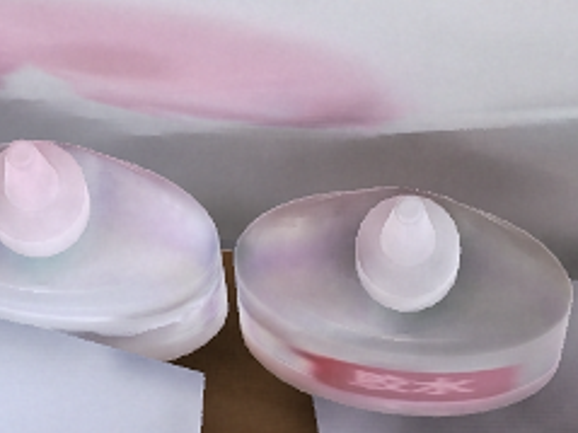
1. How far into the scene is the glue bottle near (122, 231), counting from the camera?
69.1 centimeters
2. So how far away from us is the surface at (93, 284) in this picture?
69.1 centimeters
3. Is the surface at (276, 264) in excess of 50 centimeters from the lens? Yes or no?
Yes
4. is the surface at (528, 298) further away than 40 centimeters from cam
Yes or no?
Yes
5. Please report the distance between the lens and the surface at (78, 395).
71.4 centimeters
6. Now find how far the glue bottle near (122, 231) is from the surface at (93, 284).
0.9 centimeters
